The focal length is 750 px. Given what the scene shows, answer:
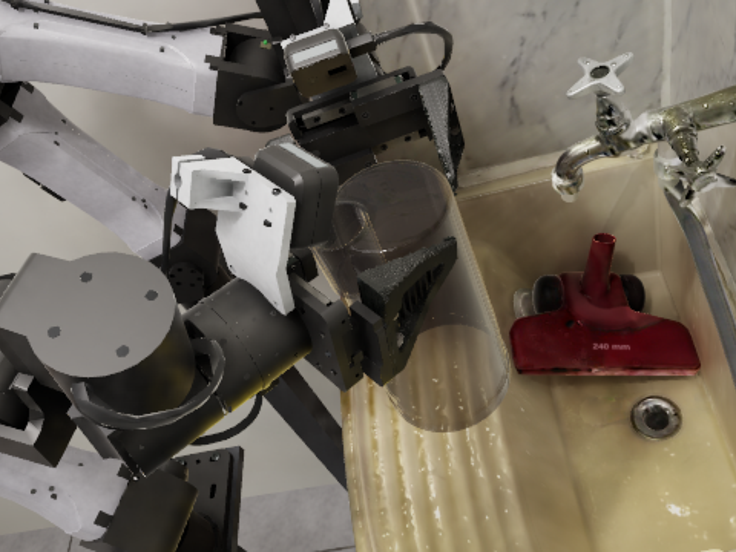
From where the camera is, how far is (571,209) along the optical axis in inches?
36.10

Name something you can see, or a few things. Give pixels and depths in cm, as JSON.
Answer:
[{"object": "tap handle", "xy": [603, 82], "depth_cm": 50.6}, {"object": "metal valve handle", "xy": [698, 175], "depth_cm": 49.3}, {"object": "metal wall tap", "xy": [666, 126], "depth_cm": 53.2}]

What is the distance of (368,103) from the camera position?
540 mm

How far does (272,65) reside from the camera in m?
0.622

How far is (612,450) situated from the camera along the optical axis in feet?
2.849

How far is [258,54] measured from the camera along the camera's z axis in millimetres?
626

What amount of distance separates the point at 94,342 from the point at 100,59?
1.236 ft

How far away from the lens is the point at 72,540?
1812 mm

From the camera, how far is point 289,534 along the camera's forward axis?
1653 millimetres

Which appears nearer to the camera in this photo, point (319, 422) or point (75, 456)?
point (75, 456)

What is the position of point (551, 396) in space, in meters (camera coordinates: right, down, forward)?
(0.228, 0.149, 0.922)

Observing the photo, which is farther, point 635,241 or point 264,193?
point 635,241

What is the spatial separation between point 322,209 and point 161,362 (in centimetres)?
10.3

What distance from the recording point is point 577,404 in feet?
2.998

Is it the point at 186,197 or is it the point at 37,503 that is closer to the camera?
the point at 186,197

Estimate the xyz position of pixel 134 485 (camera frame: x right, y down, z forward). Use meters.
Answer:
(-0.186, 0.167, 0.608)

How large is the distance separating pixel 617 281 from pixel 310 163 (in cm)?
67.0

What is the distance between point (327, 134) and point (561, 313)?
46.4 cm
